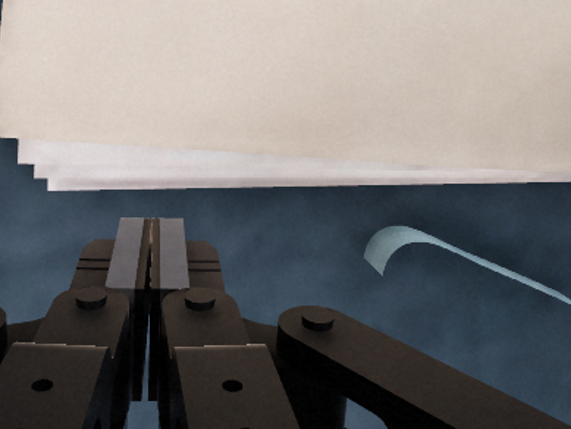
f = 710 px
whats closer to the camera pixel (372, 360) or pixel (132, 107)
Format: JSON
Answer: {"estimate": "pixel (372, 360)"}
Guess how far the light blue bent strip at pixel (394, 240) is from the lens. (in meters) Format: JSON
Answer: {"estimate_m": 0.210}
How far does the camera sit from pixel (438, 168), in meters? Format: JSON
Answer: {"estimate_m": 0.214}
How far from the camera would you say pixel (239, 387) is, in meters? Format: JSON
Answer: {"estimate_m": 0.086}
Pixel (100, 153) is how far from the light blue bent strip at pixel (394, 240), in meters? Format: JSON
Answer: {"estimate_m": 0.088}
In this picture, how far from the camera is pixel (301, 41), in meters? Format: JSON
Answer: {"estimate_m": 0.192}
What's the camera's distance to pixel (124, 132), in meters? Format: JSON
Answer: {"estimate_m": 0.189}
